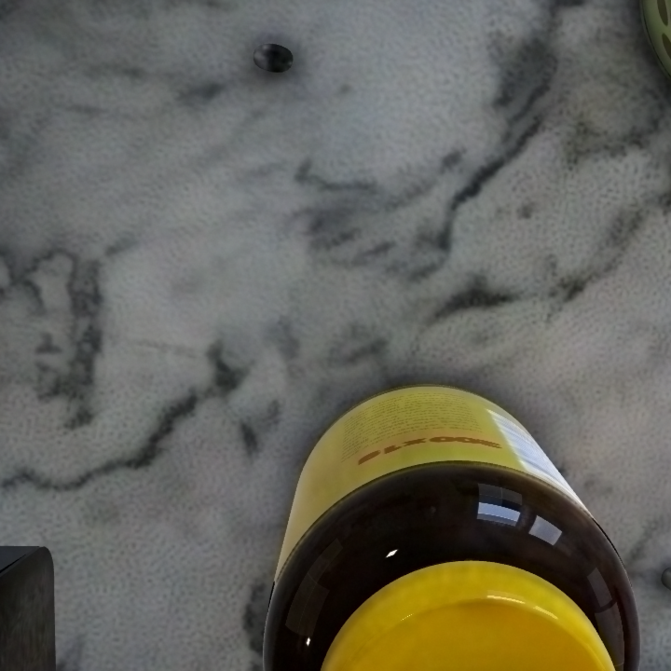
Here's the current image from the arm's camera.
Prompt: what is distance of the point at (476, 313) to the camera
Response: About 0.349 m.

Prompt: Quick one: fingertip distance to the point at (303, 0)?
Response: About 0.245 m.

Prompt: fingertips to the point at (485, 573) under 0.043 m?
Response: No.

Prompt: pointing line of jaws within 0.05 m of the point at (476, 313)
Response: Yes.

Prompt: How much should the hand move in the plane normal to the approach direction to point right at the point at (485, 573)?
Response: Right 0.003 m, down 0.016 m.

